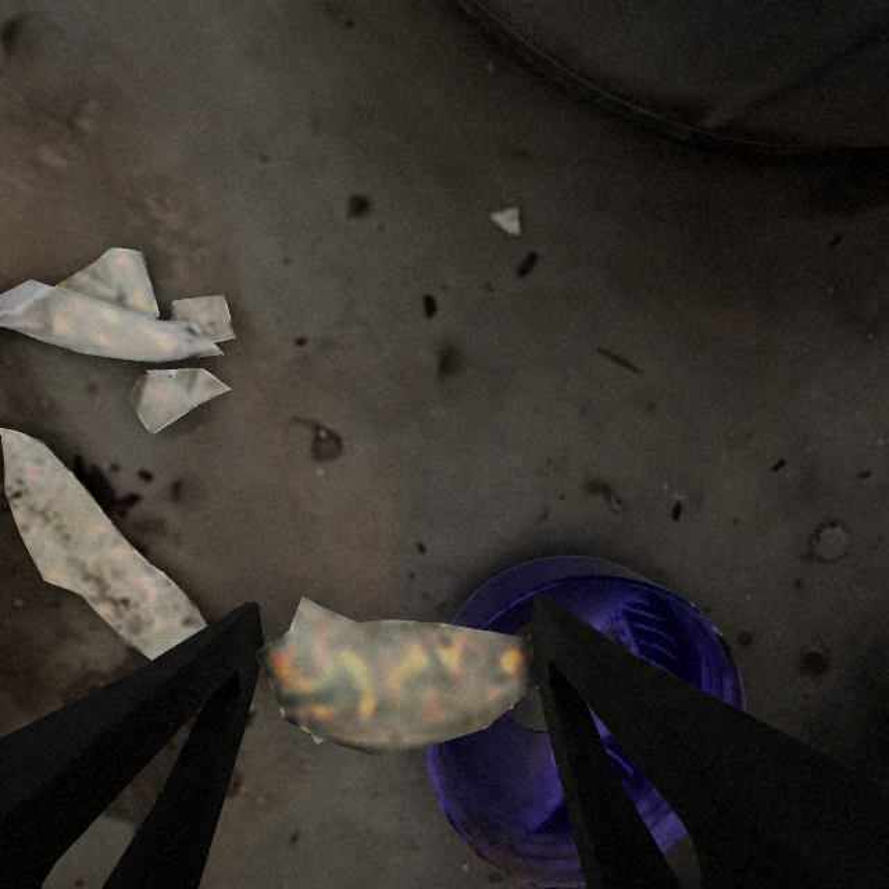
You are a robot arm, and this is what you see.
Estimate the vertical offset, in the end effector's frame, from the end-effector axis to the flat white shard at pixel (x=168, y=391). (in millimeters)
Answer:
Up: 41 millimeters.
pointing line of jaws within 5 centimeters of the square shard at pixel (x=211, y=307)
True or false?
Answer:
False.
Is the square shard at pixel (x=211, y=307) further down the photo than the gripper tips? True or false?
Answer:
False.
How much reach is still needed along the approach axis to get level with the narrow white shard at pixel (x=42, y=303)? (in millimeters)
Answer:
Roughly 75 millimeters.
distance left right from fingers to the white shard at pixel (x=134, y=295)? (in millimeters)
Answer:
Left: 89 millimeters.
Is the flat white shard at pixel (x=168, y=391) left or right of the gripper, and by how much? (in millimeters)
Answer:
Left: 79 millimeters.
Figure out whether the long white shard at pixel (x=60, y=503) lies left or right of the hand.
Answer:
Left.
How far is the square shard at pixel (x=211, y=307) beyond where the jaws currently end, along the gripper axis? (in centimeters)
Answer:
Roughly 7.8 centimeters.
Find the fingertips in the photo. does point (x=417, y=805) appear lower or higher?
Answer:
Lower.
